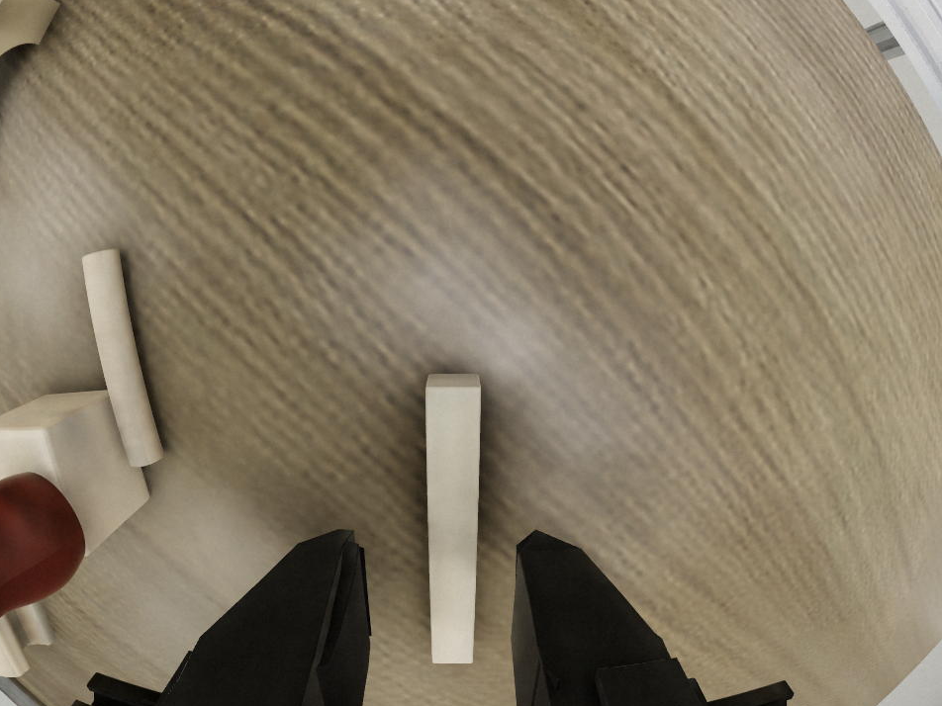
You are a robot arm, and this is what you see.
(1) How far are the pincers' tips from the point at [764, 621]? Use inches. Tell me briefly.
Solution: Looks like 4.3 inches.
(2) Tell me the distance from the camera to the small wooden rod. Use inches. Tell me briefly.
Solution: About 3.5 inches from the camera.
(3) Which way and how far, on each of its three axes, should the hand travel to reach the point at [161, 94]? Use inches. Answer in a sentence.
Solution: It's 2.4 inches to the left, 3.9 inches up and 0.7 inches forward.
(4) From the jaws, how far left or right is the small wooden rod? Use inches. Tell me briefly.
Solution: Roughly 2.7 inches to the left.
